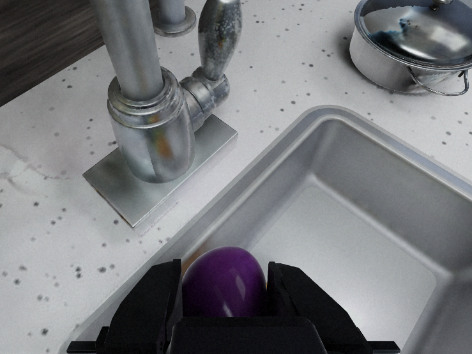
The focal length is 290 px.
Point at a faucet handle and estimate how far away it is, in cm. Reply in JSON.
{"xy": [213, 85], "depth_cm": 17.2}
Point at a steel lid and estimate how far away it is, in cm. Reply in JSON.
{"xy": [414, 16], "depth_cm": 20.9}
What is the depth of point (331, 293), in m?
0.221
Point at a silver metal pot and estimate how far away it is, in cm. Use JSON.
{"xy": [403, 79], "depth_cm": 21.7}
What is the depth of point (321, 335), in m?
0.081
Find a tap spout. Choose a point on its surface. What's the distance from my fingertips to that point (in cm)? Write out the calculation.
Where the fingertips would meet: at (224, 282), depth ≈ 12.9 cm
Tap spout: at (126, 43), depth ≈ 10.5 cm
Forward = object depth - fingertip depth = 10.5 - 12.9 = -2.4 cm
Right of the fingertips ≈ -3.7 cm
Down from the fingertips ≈ -9.4 cm
Straight-line distance = √(forward² + right² + down²) = √((-2.4)² + (-3.7)² + (-9.4)²) = 10.4 cm
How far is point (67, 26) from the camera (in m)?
0.231
